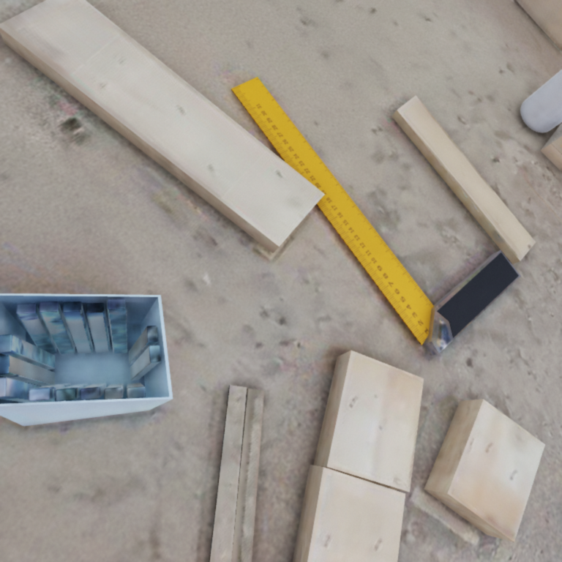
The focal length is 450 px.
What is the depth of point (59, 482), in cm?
33.5
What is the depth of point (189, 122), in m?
0.435
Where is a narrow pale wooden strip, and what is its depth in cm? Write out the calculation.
Pixel: (414, 112)
Edges: (403, 105), (525, 254)
Size in pixels = √((525 - 403)² + (254 - 105)²) = 193 px
Real size ≈ 23.1 cm
Depth = focal length × real size / size in pixels = 450 × 23.1 / 193 = 53.9 cm
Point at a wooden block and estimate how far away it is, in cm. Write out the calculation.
Pixel: (498, 488)
Edges: (467, 520), (508, 417)
Size in pixels = √((508 - 467)² + (520 - 417)²) = 111 px
Real size ≈ 10.2 cm
Depth = focal length × real size / size in pixels = 450 × 10.2 / 111 = 41.4 cm
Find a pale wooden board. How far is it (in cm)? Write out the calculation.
Pixel: (242, 166)
Edges: (28, 8), (300, 221)
Size in pixels = √((300 - 28)² + (221 - 8)²) = 345 px
Real size ≈ 32.2 cm
Depth = focal length × real size / size in pixels = 450 × 32.2 / 345 = 42.0 cm
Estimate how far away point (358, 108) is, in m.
0.544
